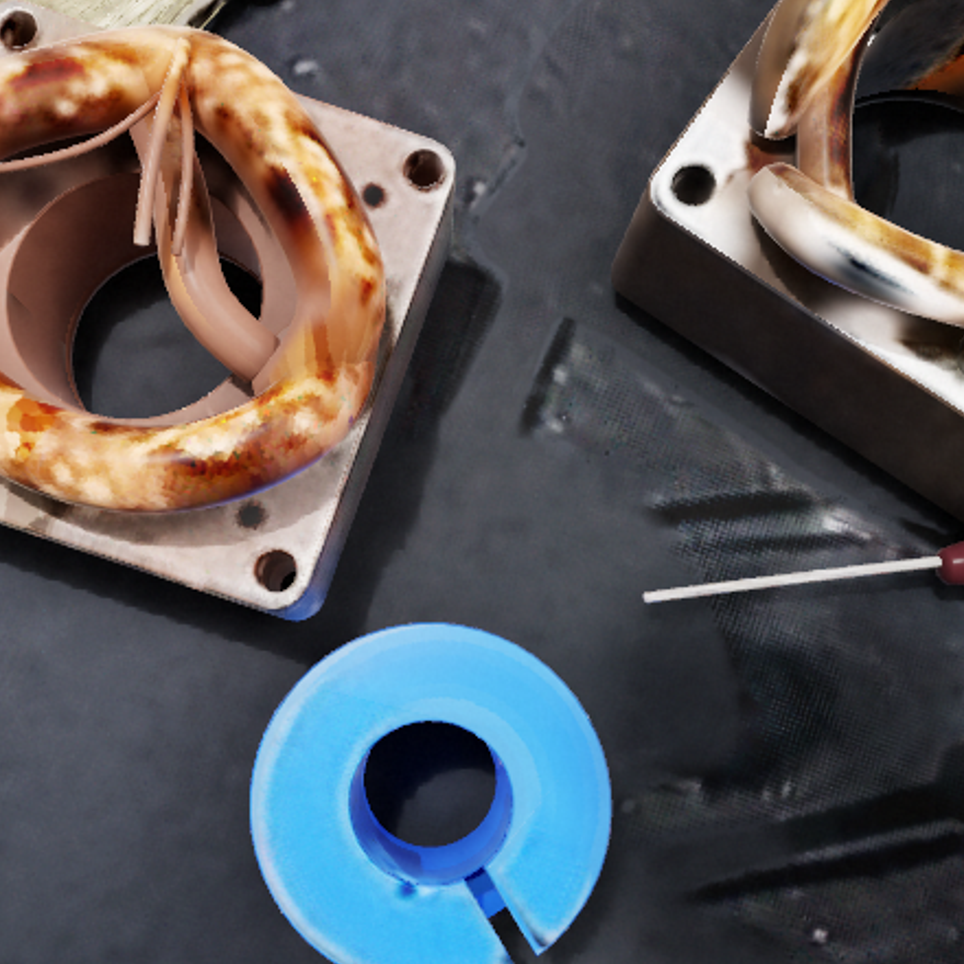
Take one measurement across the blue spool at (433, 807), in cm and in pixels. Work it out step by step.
Actual span ≈ 5.0 cm
Edge pixels: (250, 807), (610, 807)
Span in the image = 610 − 250 = 360 px
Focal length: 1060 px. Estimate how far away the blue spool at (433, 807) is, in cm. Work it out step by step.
Depth = focal length × actual span / span in the image = 1060 × 5.0 / 360 = 14.7 cm
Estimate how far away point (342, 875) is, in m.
0.145
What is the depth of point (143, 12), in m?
0.179
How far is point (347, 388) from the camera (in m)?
0.142
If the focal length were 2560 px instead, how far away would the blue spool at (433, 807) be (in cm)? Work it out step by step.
Depth = focal length × actual span / span in the image = 2560 × 5.0 / 360 = 35.6 cm
